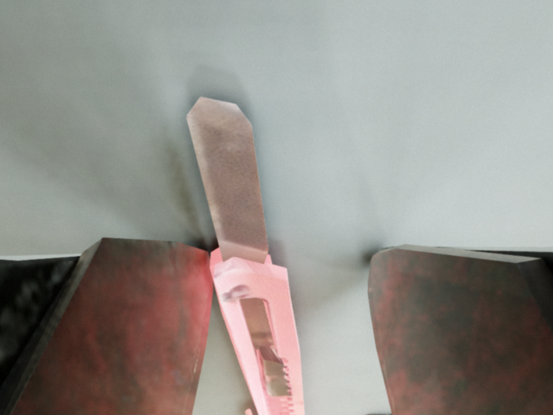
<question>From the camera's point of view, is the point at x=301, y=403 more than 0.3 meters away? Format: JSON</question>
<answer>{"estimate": false}</answer>
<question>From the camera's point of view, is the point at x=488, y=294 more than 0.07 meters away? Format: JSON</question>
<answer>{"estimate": false}</answer>
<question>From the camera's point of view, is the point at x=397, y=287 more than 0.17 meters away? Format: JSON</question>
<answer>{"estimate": false}</answer>
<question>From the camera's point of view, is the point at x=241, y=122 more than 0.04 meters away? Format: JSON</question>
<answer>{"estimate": true}</answer>
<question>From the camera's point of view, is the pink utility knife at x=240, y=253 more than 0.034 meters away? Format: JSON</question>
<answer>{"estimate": true}</answer>
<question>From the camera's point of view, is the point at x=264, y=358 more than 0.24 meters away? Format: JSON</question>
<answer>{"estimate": false}</answer>
